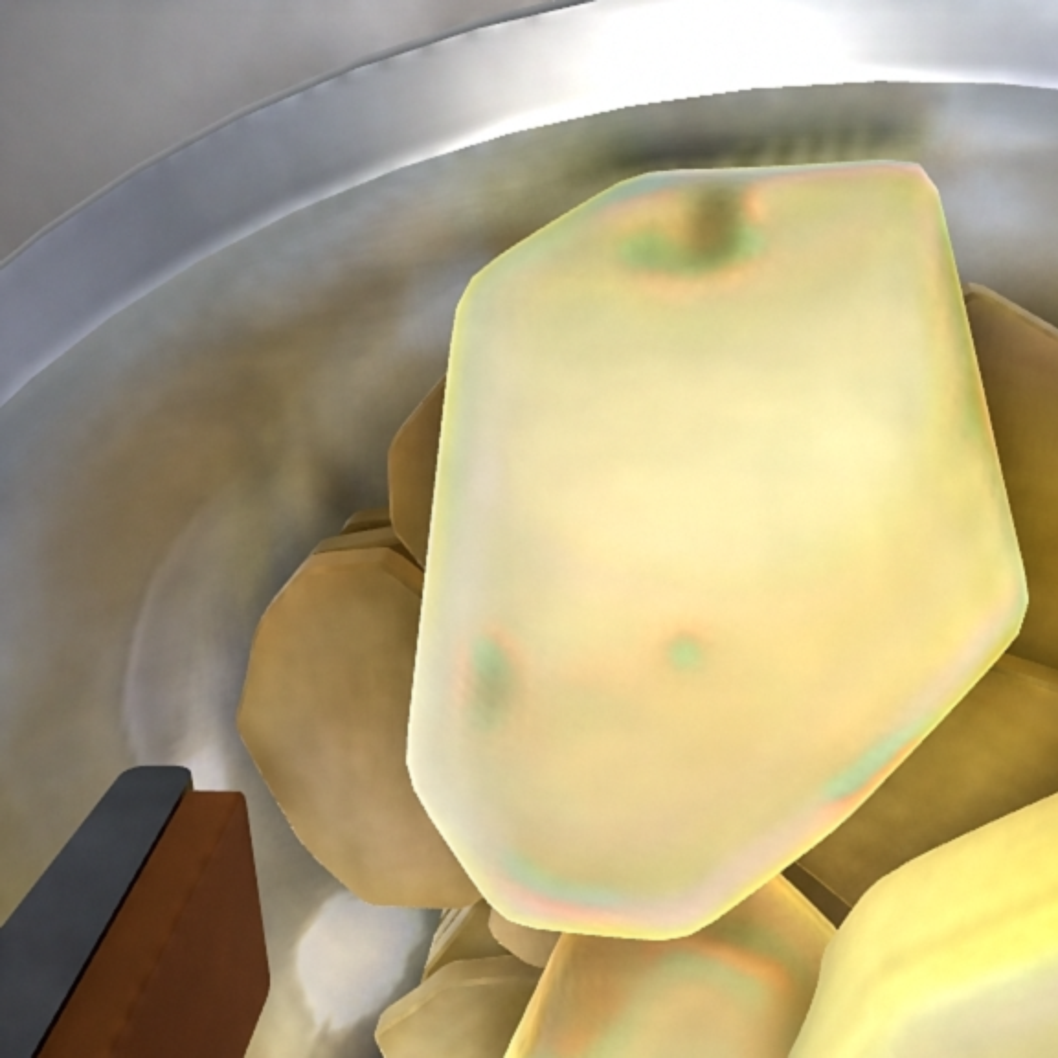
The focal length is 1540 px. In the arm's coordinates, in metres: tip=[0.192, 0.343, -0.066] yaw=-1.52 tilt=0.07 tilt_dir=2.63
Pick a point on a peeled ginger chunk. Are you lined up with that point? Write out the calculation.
Peeled ginger chunk: pixel (610, 546)
Going straight down, the gripper lands at: (778, 616)
Error right in the picture: about -0.013 m
Error up in the picture: about 0.005 m
Picture right, in the arm's axes = (cos(yaw), sin(yaw)) = (cos(-1.52), sin(-1.52)) = (0.051, -0.999)
Picture up, in the arm's axes = (-sin(yaw), cos(yaw)) = (0.999, 0.051)
Move = error right * picture right + error up * picture up = -0.013 * (0.051, -0.999) + 0.005 * (0.999, 0.051) = (0.004, 0.013) m
Target = tip + move = (0.192, 0.343) + (0.004, 0.013) = (0.196, 0.356) m
Distance to move = sqrt(0.004^2 + 0.013^2) = 0.014 m
Lined up (within 0.02 m)? 0.014 < 0.02, so yes
